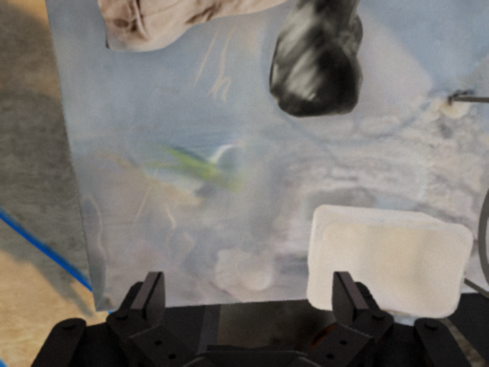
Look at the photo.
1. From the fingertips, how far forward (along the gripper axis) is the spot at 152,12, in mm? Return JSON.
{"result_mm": 145}
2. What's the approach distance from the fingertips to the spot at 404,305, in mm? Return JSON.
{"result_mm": 125}
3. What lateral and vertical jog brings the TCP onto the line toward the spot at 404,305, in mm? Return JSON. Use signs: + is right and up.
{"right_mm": 139, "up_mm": -88}
